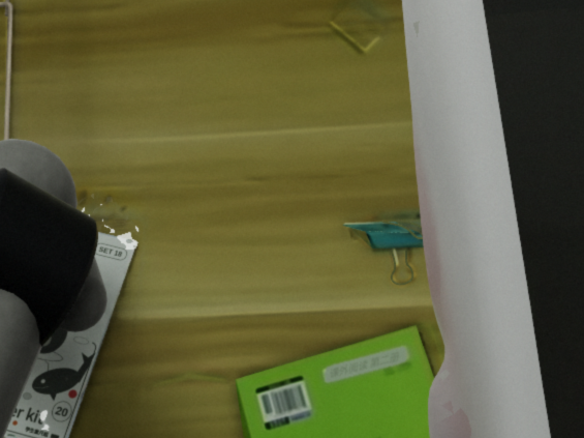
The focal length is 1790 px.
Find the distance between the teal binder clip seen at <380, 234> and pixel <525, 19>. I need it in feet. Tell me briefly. Straight line: 3.2 ft.
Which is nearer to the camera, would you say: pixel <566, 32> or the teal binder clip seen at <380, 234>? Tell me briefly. That's the teal binder clip seen at <380, 234>.
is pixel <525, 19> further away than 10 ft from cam no
